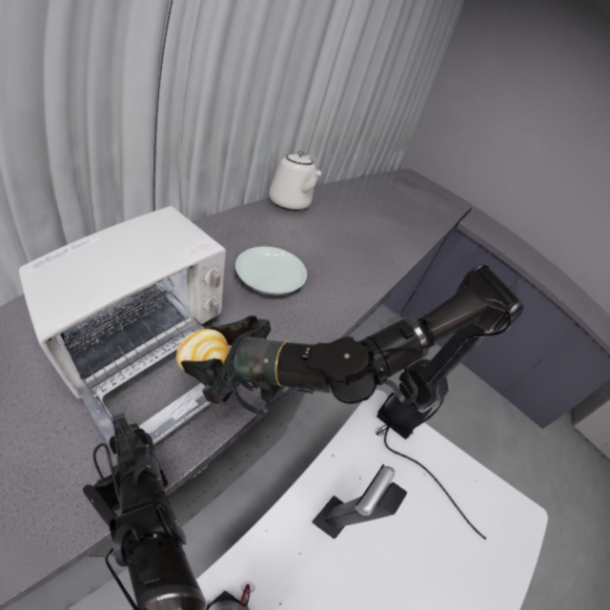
Input: Depth reading at the kettle at (286, 194)? Give it in mm.
Output: 1057
Input: Range to the light green plate at (282, 271)? Give it in mm.
Output: 839
Input: How far from the camera would you say the striped croissant bread at (201, 347) is? Give it in mm.
Output: 394
Input: Roughly how far is the spot at pixel (137, 477) from the kettle at (286, 194) in the actual scene? Give it in mm.
Output: 1003
Input: How far from the camera would you say the spot at pixel (335, 255) is? Give it in mm.
Output: 963
Input: How far away from the viewer does the spot at pixel (172, 413) sit? Give it in mm.
Output: 454
Input: I need the actual distance from the light green plate at (282, 271) to the striped croissant bread at (201, 347), not the on-screen one. Give it in mm.
Output: 477
Input: How far is the spot at pixel (137, 477) from me, looking through this camera? Give it in mm.
Output: 257
